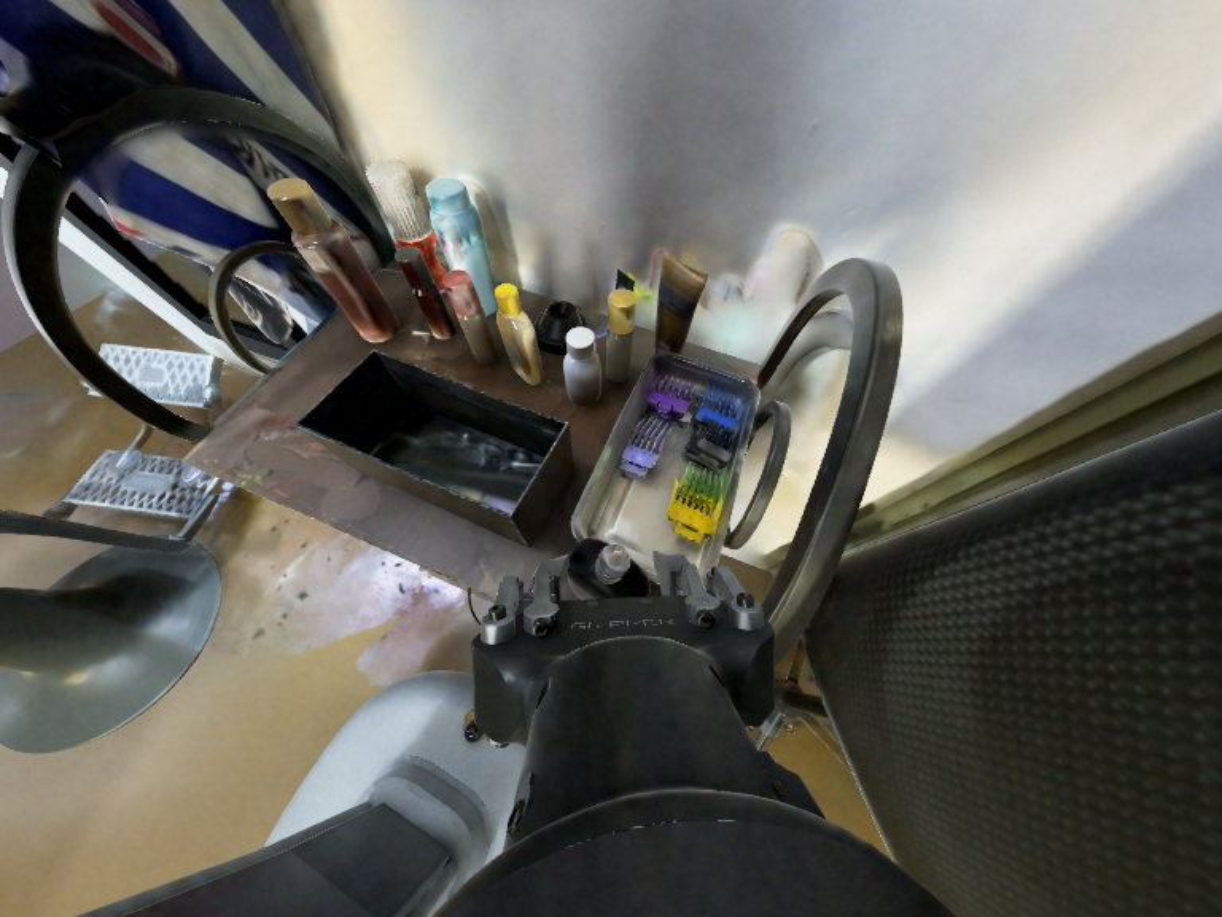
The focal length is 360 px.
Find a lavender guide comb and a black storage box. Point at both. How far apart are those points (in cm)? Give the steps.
Lavender guide comb: at (637, 452), depth: about 39.5 cm
Black storage box: at (447, 427), depth: about 43.3 cm
Difference in the image plane: about 22.8 cm
Depth difference = 43.3 - 39.5 = 3.8 cm
Straight-line distance = sqrt(difference in the image plane^2 + depth difference^2) = sqrt(22.8^2 + 3.8^2) = 23.1 cm
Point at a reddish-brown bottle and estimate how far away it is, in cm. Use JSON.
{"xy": [325, 257], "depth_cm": 39.5}
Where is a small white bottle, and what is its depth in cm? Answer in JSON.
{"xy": [576, 378], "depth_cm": 40.9}
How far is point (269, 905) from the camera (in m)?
0.347
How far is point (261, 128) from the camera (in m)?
0.386
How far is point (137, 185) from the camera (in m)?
0.333
